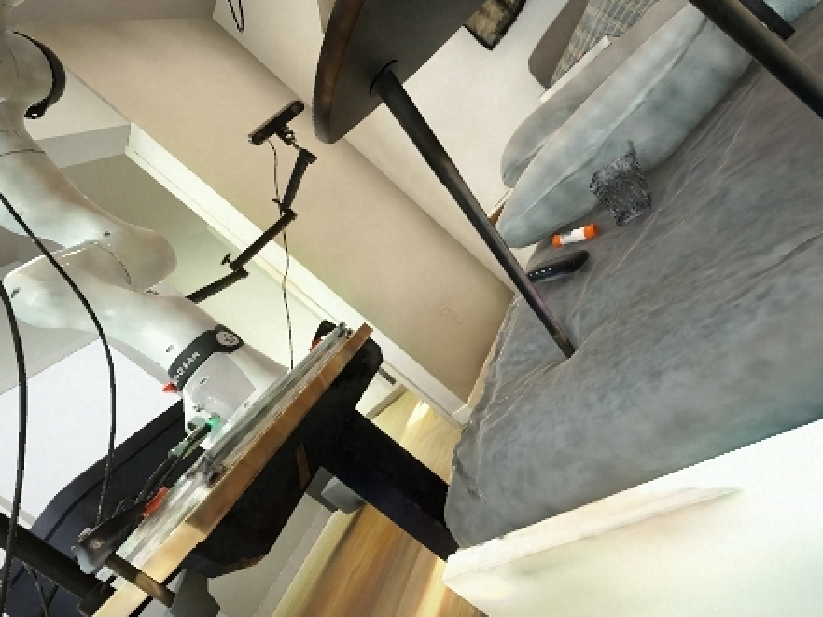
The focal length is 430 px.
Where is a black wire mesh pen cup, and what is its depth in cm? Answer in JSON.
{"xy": [637, 211], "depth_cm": 88.4}
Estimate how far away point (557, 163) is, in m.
0.998
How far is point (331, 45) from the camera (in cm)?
44.2
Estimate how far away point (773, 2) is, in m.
0.868
